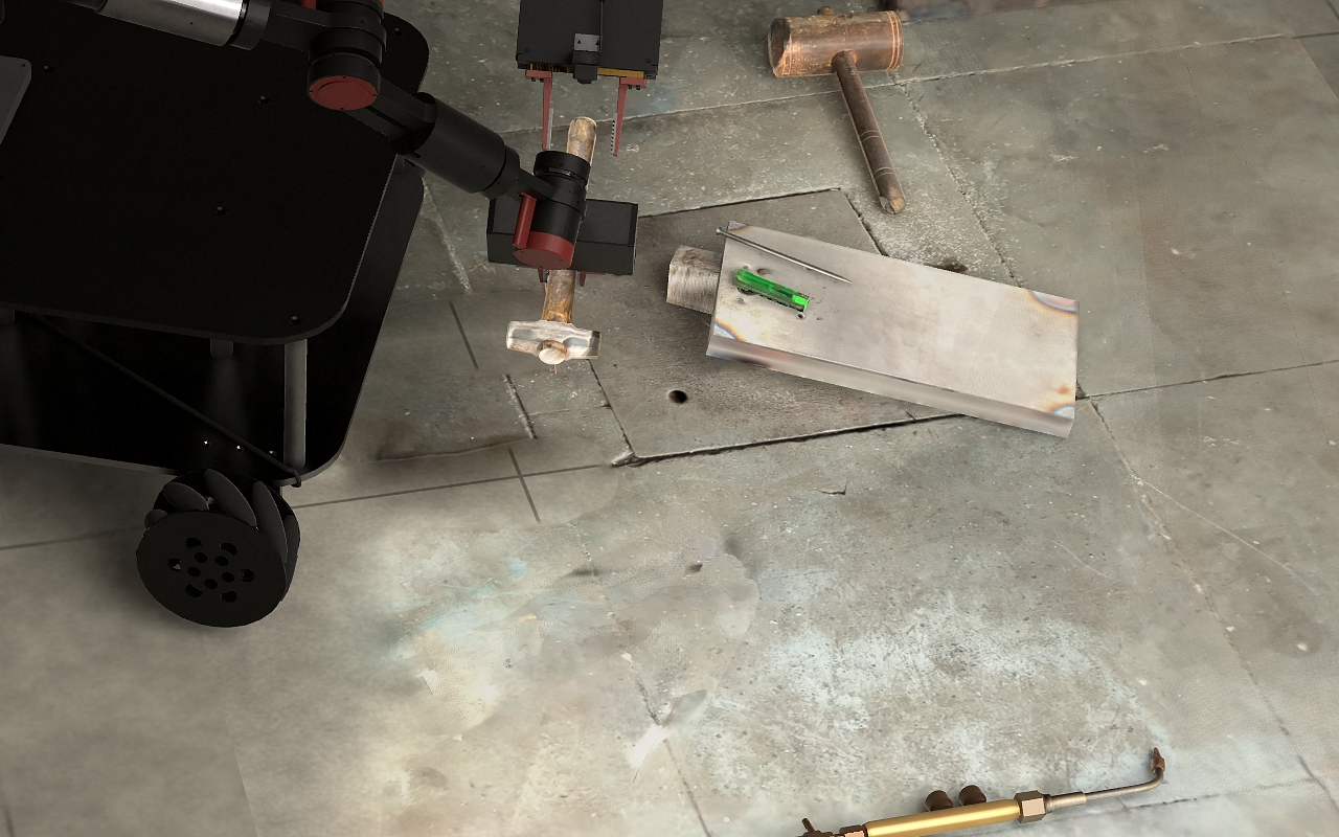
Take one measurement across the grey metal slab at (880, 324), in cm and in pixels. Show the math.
True span ≈ 38.5 cm
Endpoints: (716, 287), (1076, 370)
Apparent span = √((1076 - 716)² + (370 - 287)²) = 369 px
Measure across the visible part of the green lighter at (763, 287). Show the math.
True span ≈ 8.2 cm
Endpoints: (734, 276), (807, 305)
Apparent span = √((807 - 734)² + (305 - 276)²) = 79 px
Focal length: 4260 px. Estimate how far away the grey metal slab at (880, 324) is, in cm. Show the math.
Distance from the camera = focal length · true span / apparent span = 4260 · 38.5 / 369 = 444.5 cm
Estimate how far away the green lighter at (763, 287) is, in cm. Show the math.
Distance from the camera = focal length · true span / apparent span = 4260 · 8.2 / 79 = 442.2 cm
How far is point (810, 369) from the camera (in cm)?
436.7
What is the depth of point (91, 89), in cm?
420.2
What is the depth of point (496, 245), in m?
4.035
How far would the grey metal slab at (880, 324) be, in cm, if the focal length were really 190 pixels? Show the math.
Distance from the camera = focal length · true span / apparent span = 190 · 38.5 / 369 = 19.8 cm
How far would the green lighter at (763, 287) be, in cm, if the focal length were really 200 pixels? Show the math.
Distance from the camera = focal length · true span / apparent span = 200 · 8.2 / 79 = 20.8 cm
